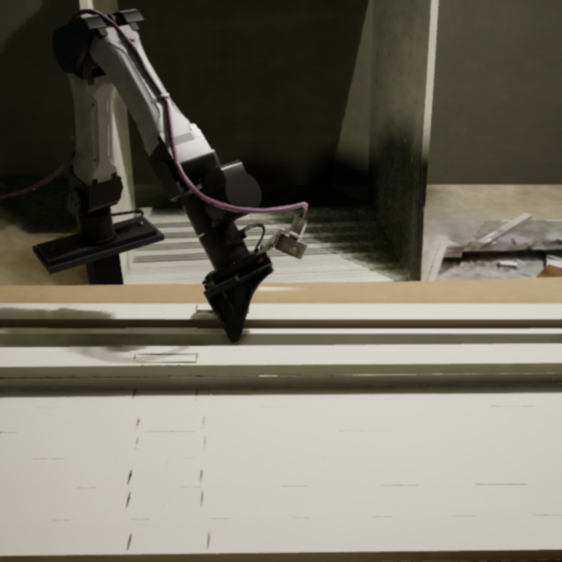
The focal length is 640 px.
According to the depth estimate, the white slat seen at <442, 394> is 85.1 centimetres from the camera.
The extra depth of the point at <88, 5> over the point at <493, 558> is 144.9 centimetres.
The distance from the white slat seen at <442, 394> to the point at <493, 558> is 23.1 centimetres.
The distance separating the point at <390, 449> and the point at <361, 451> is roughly 3.6 centimetres.
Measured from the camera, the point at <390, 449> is 77.1 centimetres away.
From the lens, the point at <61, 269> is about 115.8 centimetres away.
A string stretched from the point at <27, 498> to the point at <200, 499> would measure 19.0 centimetres.
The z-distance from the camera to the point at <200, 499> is 70.8 centimetres.
